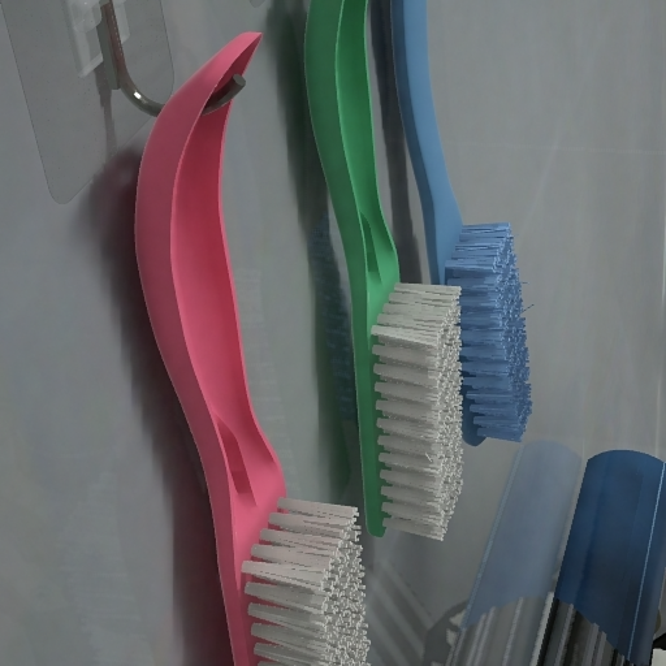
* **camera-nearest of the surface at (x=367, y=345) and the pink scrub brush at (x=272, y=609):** the pink scrub brush at (x=272, y=609)
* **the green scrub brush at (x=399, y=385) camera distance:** 0.427 m
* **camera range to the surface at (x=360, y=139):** 0.406 m
